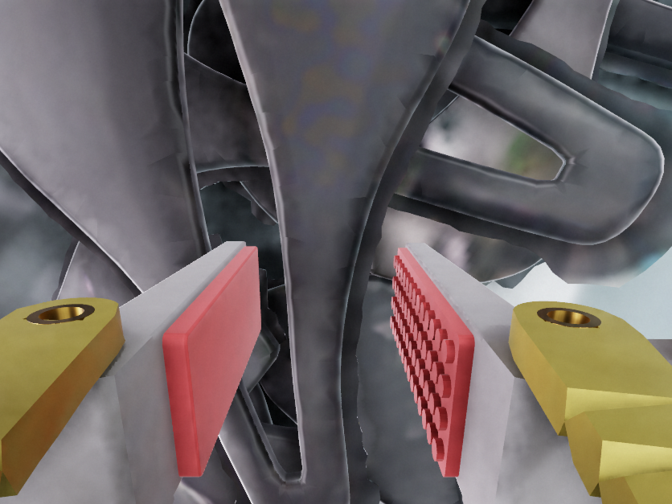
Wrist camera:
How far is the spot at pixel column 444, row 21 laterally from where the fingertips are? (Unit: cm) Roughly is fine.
right: 3 cm
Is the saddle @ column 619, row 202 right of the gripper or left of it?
right
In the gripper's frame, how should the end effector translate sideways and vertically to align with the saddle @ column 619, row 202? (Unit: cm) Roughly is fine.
right: 8 cm, then up: 2 cm
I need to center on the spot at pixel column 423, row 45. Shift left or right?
right
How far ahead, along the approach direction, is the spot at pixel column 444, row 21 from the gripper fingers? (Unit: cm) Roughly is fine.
2 cm
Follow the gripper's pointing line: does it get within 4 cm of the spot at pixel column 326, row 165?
yes
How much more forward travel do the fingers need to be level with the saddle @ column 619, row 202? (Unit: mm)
14 mm
